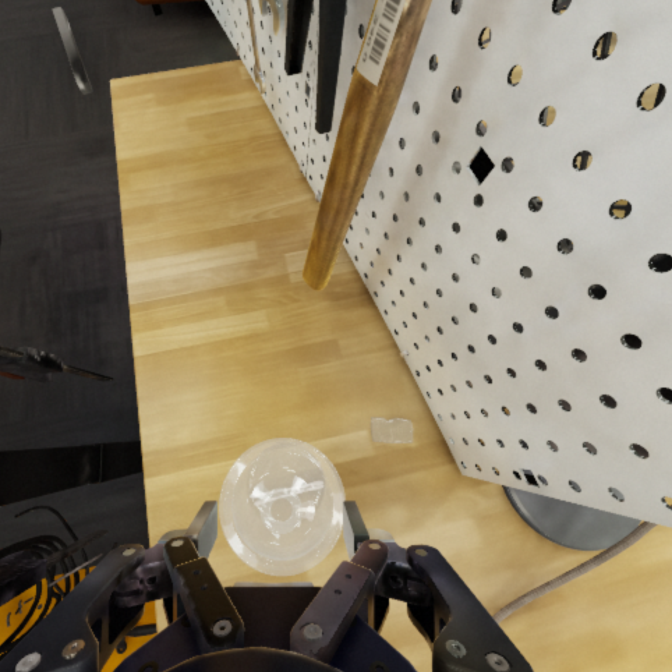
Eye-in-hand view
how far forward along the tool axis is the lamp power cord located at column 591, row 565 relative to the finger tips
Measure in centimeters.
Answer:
7.4 centimeters.
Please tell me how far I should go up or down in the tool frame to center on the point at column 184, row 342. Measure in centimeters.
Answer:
11.5 centimeters up.
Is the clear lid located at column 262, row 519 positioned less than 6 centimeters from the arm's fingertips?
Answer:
Yes.
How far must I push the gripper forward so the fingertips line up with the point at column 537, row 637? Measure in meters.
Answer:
0.110 meters.
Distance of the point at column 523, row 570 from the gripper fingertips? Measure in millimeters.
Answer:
287 millimeters.
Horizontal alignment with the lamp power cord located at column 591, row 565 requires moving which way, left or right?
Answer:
Right.
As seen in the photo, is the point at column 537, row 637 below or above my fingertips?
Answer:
Below.
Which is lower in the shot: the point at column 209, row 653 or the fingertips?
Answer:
The point at column 209, row 653.
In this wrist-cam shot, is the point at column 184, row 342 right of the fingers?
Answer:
No.
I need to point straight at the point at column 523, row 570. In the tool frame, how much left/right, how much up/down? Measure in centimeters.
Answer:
23.4 centimeters right, 11.4 centimeters down.
